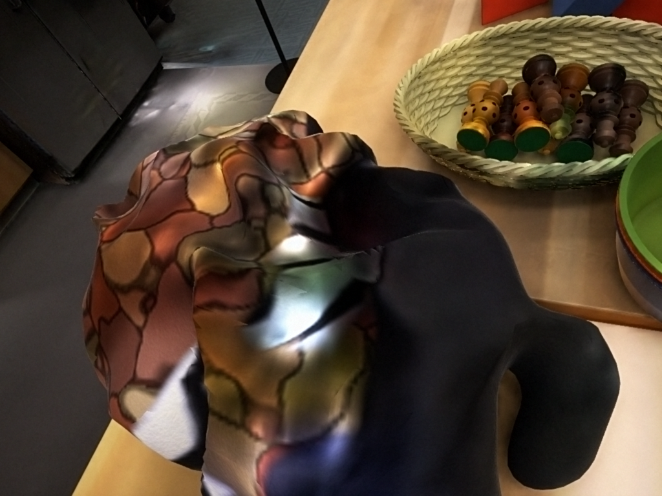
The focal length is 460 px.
When you look at this picture and think about how far things are from the camera, which would you say is nearer, the spot at (455, 282) or the chessman @ (608, 84)? Format: JSON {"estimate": "spot at (455, 282)"}
What's the range from the camera to the spot at (188, 156), in millimeters? Format: JSON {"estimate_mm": 287}
Where along the depth axis is the spot at (99, 281), counting from the camera, in millimeters? Format: JSON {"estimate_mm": 263}
Quick one: the spot at (219, 237) nearer the lens than the spot at (408, 475)? Format: JSON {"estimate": false}
Tell me the distance from the camera to the spot at (217, 420). In millimeters, please. Format: JSON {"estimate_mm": 181}
Please report the distance between the lens and the spot at (522, 279). In millimeters, please. Format: JSON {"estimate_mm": 339}
Estimate the distance that separates the chessman @ (608, 84) and the spot at (522, 279). In millimeters, please. Format: JSON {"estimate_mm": 174}
